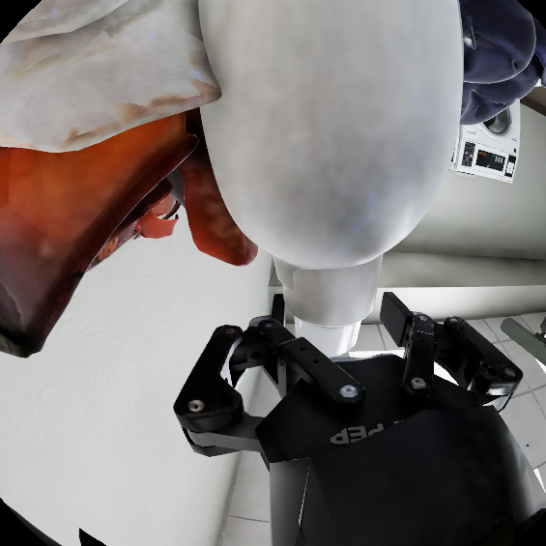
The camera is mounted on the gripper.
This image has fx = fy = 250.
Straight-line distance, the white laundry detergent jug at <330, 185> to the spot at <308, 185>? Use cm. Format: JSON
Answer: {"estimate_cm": 0.6}
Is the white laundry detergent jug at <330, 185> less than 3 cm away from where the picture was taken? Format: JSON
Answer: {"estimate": false}
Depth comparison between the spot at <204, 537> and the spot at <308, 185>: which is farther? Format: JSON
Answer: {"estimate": "spot at <204, 537>"}
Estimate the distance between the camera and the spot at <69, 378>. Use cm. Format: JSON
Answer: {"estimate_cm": 26.2}
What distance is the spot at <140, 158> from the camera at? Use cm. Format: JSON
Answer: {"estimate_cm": 9.0}
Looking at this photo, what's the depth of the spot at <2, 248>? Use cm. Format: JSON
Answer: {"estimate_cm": 6.8}
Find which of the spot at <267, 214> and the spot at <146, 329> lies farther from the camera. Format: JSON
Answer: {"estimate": "spot at <146, 329>"}
